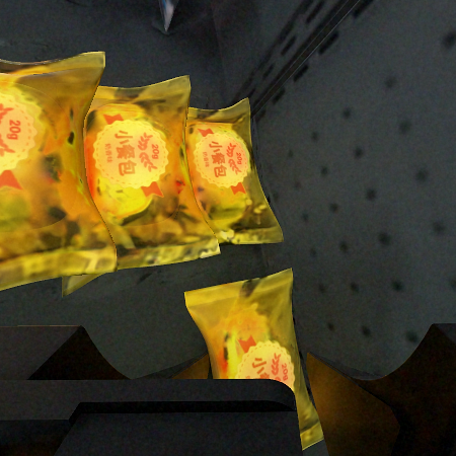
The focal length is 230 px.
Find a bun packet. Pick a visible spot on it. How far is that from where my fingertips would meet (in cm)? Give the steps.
Where the fingertips would meet: pixel (258, 359), depth ≈ 14.1 cm
Bun packet: pixel (142, 209), depth ≈ 12.6 cm
Ahead = object depth − fingertip depth = 12.6 − 14.1 = -1.5 cm
Right of the fingertips ≈ -6.4 cm
Down from the fingertips ≈ -9.1 cm
Distance = √(ahead² + right² + down²) = √((-1.5)² + (-6.4)² + (-9.1)²) = 11.2 cm
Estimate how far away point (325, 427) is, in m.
0.107
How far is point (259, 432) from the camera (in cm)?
2.9
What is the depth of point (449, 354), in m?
0.042
